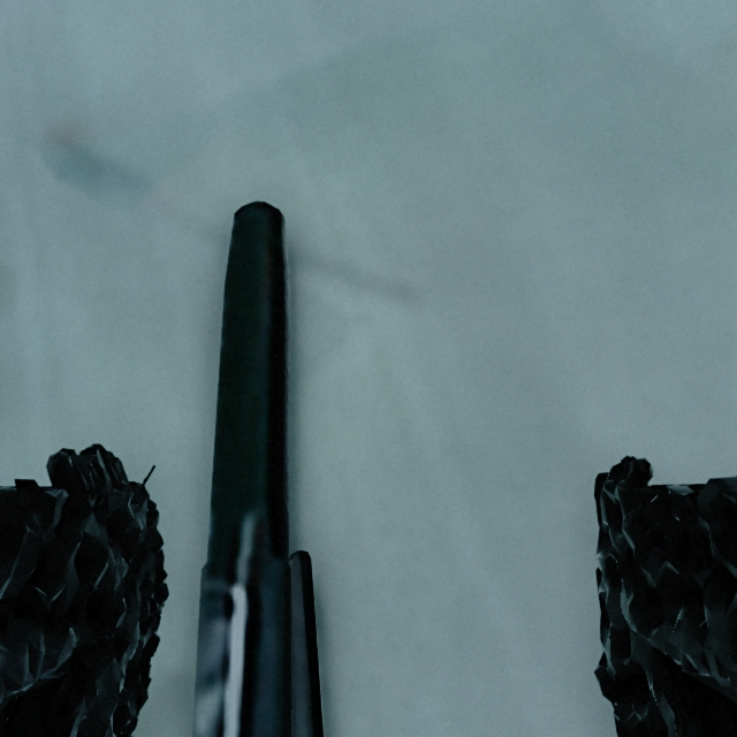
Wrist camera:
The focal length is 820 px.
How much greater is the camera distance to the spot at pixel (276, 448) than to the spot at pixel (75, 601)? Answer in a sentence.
The spot at pixel (276, 448) sits 2.0 inches further back.
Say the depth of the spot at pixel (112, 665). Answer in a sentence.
The camera is 2.6 inches from the spot at pixel (112, 665).
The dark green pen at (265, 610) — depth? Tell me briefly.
Looks like 3.9 inches.
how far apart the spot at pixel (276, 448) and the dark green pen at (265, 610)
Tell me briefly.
Close to 0.9 inches.
